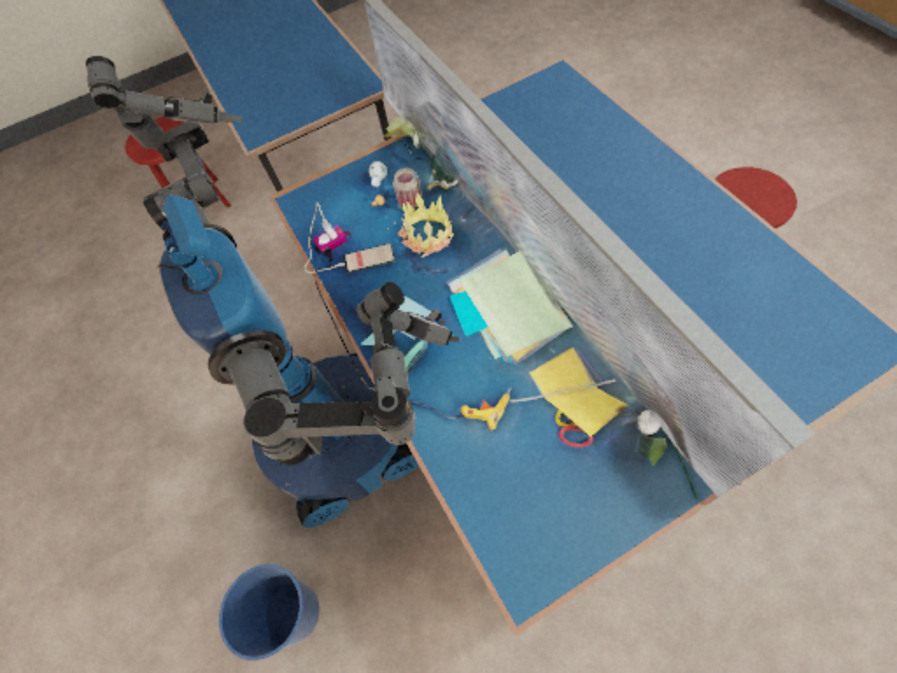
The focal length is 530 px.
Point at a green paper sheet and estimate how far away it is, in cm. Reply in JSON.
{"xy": [522, 314], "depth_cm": 156.0}
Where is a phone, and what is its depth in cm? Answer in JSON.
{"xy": [386, 251], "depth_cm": 173.3}
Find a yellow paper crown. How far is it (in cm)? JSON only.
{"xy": [412, 216], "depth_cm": 175.4}
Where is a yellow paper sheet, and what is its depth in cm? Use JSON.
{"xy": [596, 410], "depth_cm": 139.6}
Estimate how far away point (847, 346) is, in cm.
142.6
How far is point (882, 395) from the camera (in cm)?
209.9
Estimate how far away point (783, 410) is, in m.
0.981
